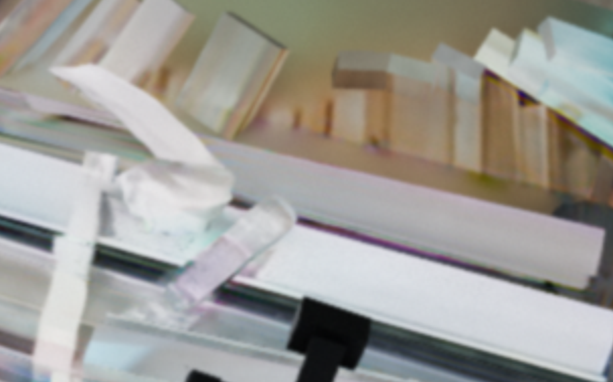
The camera is separated from the translucent bottle near (261, 233) by 1.28 m.
The actual distance between the translucent bottle near (261, 233) and the point at (599, 314) is close to 0.33 m.
The camera sees the point at (577, 334) at a depth of 1.27 m.
